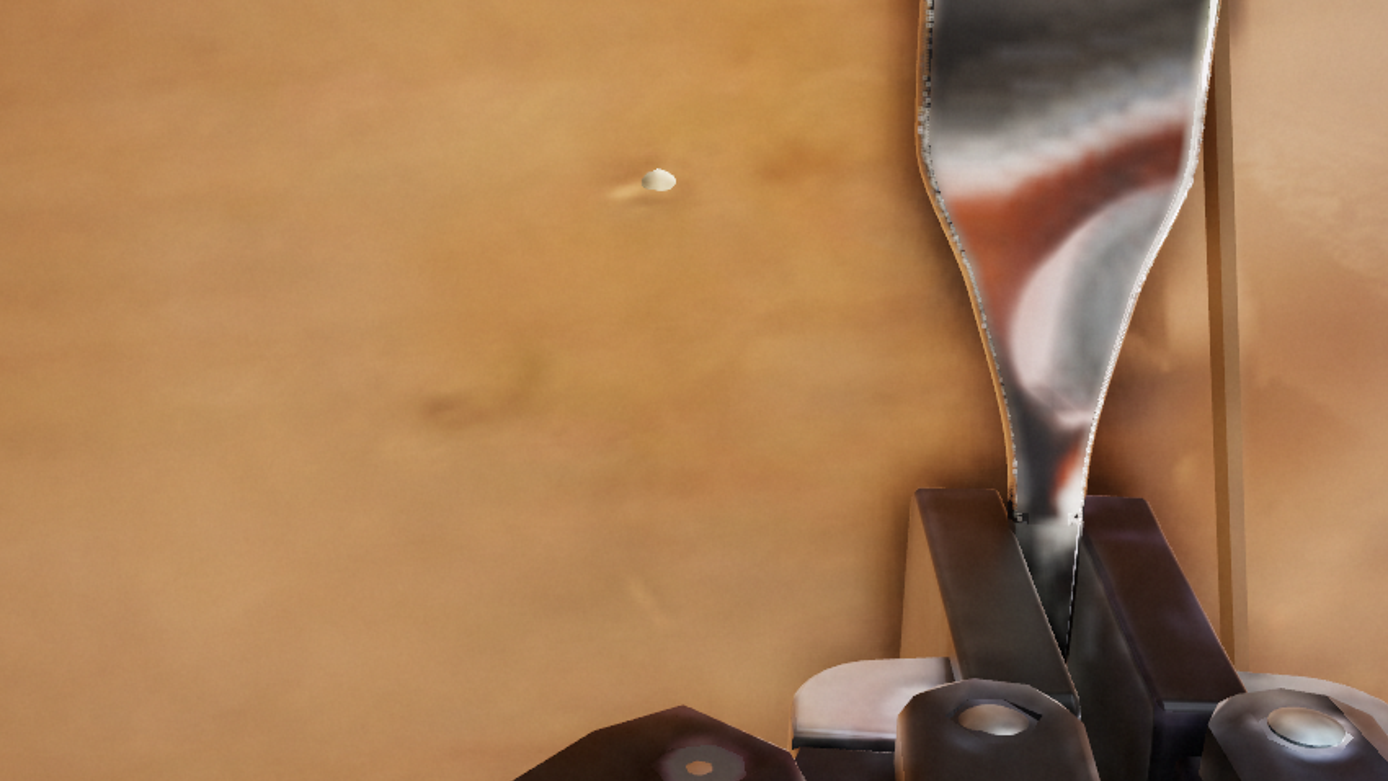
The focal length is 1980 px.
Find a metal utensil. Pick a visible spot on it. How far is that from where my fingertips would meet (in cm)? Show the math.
Where the fingertips would meet: at (1018, 607), depth ~ 16.8 cm
Metal utensil: at (1058, 134), depth ~ 15.6 cm
Forward = object depth - fingertip depth = 15.6 - 16.8 = -1.2 cm
Right of the fingertips ~ 0.1 cm
Down from the fingertips ~ -3.9 cm
Total distance = sqrt(forward**2 + right**2 + down**2) = sqrt((-1.2)**2 + 0.1**2 + (-3.9)**2) = 4.1 cm
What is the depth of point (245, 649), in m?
0.170
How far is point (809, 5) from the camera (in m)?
0.155
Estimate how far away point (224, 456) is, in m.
0.165
